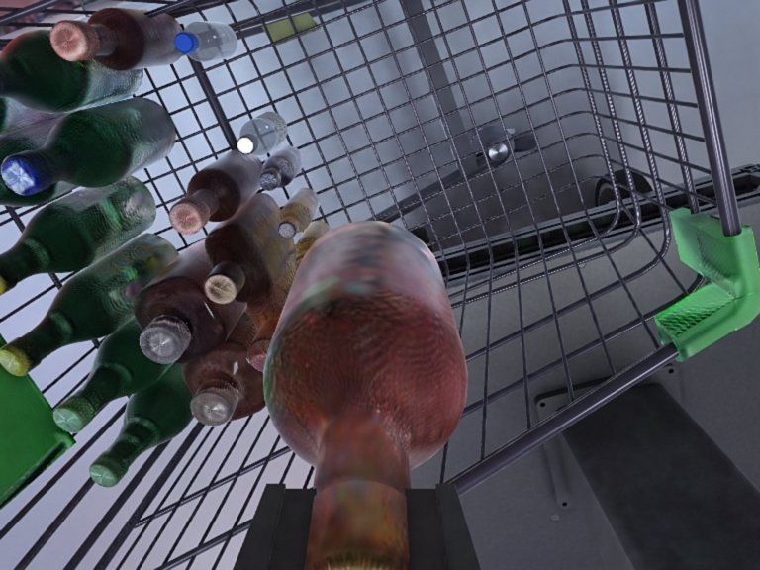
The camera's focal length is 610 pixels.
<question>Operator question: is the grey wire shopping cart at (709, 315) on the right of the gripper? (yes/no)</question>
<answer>yes</answer>
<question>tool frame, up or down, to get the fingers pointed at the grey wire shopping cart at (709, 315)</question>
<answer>down</answer>
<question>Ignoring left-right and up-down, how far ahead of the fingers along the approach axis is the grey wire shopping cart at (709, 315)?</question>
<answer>0.241 meters</answer>
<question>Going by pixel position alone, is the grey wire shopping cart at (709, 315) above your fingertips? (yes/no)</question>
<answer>yes</answer>
